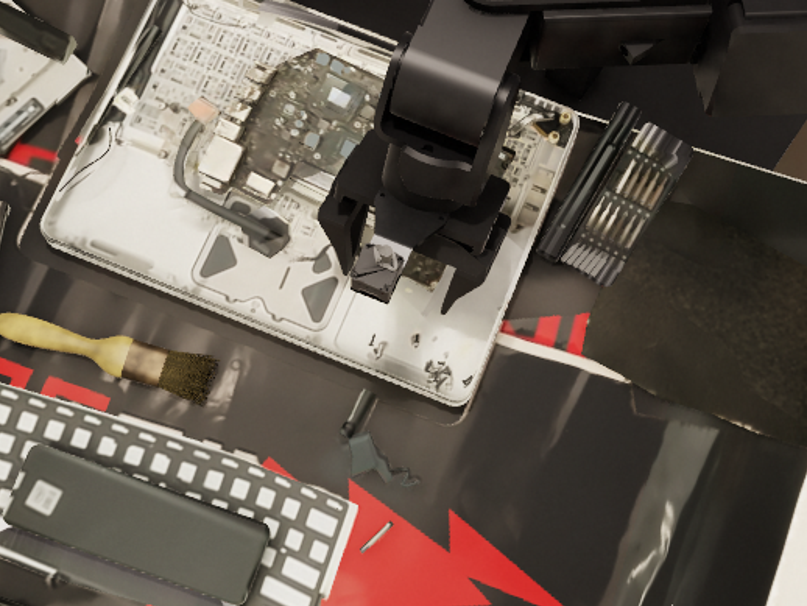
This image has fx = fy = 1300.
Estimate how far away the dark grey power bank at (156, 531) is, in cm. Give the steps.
Actual span ≈ 17.7 cm
Edges: (15, 481), (258, 567)
Span in the image = √((258 − 15)² + (567 − 481)²) = 258 px
Depth = focal length × actual span ÷ span in the image = 1300 × 17.7 ÷ 258 = 89.2 cm
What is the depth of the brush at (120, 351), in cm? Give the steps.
Actual span ≈ 15.5 cm
Edges: (4, 313), (208, 381)
Span in the image = √((208 − 4)² + (381 − 313)²) = 215 px
Depth = focal length × actual span ÷ span in the image = 1300 × 15.5 ÷ 215 = 93.7 cm
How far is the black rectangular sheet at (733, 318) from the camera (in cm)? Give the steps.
Actual span ≈ 13.6 cm
Edges: (686, 406), (772, 247)
Span in the image = √((772 − 686)² + (406 − 247)²) = 181 px
Depth = focal length × actual span ÷ span in the image = 1300 × 13.6 ÷ 181 = 97.7 cm
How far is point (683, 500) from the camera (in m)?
0.91
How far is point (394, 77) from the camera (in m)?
0.77
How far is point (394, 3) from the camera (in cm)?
153.3
